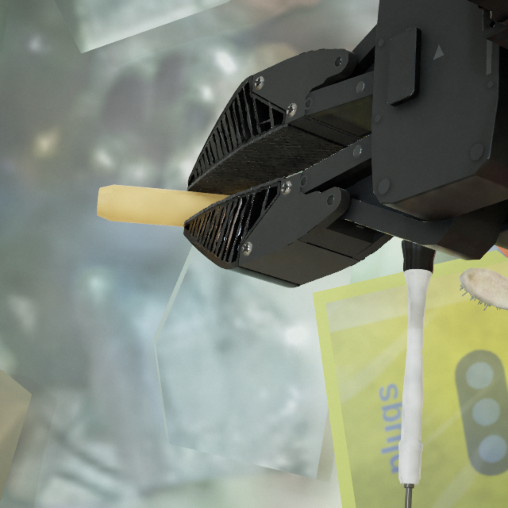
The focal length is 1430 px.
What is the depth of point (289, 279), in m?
0.473
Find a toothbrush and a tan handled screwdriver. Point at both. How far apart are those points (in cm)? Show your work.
Toothbrush: at (473, 280), depth: about 54.9 cm
Tan handled screwdriver: at (180, 210), depth: about 50.8 cm
Offset across the image: about 11.3 cm
Depth offset = 54.9 - 50.8 = 4.1 cm
Straight-line distance = sqrt(offset across the image^2 + depth offset^2) = sqrt(11.3^2 + 4.1^2) = 12.0 cm
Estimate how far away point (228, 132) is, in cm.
49.0
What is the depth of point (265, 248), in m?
0.453
